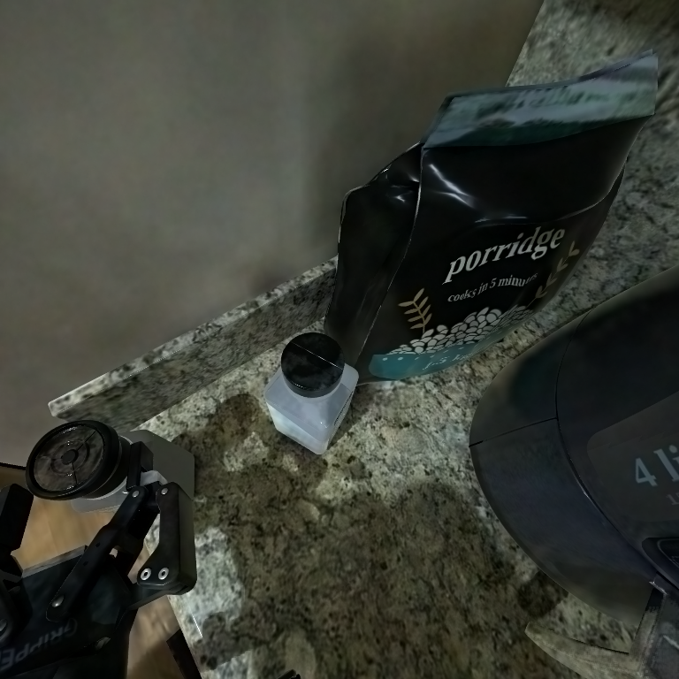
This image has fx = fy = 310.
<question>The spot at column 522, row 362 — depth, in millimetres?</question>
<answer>Around 370 millimetres</answer>
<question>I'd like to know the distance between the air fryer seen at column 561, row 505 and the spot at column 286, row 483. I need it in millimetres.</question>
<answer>Around 274 millimetres</answer>
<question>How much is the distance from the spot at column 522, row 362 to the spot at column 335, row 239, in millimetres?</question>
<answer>Around 272 millimetres</answer>
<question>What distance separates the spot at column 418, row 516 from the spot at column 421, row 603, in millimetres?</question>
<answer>Around 79 millimetres</answer>
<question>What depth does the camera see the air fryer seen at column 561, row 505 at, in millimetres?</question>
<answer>Around 254 millimetres</answer>
